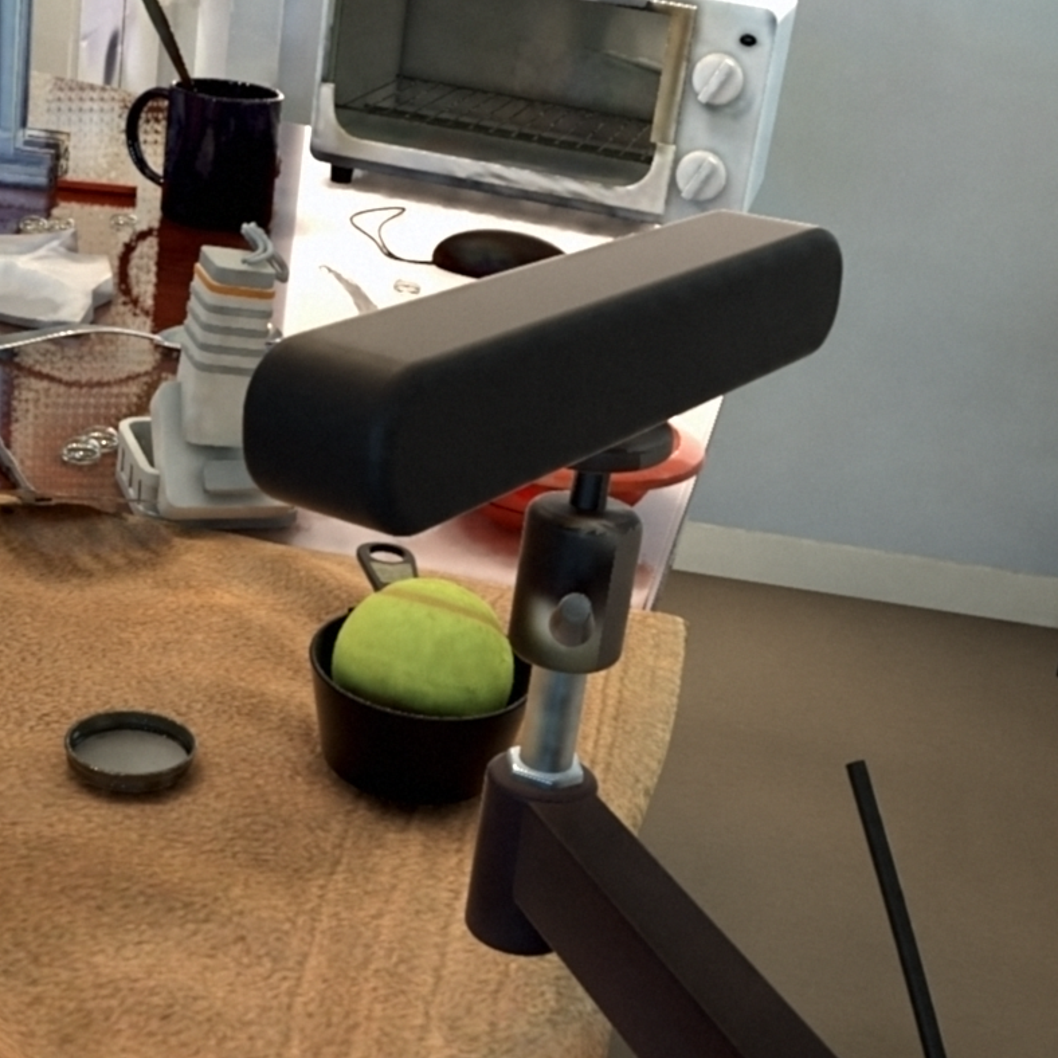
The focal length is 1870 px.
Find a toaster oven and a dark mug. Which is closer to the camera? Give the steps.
Toaster oven: pixel (529, 118), depth ≈ 149.3 cm
Dark mug: pixel (212, 173), depth ≈ 134.1 cm
Depths: 134.1 < 149.3
Closer: dark mug
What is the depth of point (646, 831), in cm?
218.7
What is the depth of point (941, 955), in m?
2.034
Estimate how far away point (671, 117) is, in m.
1.468
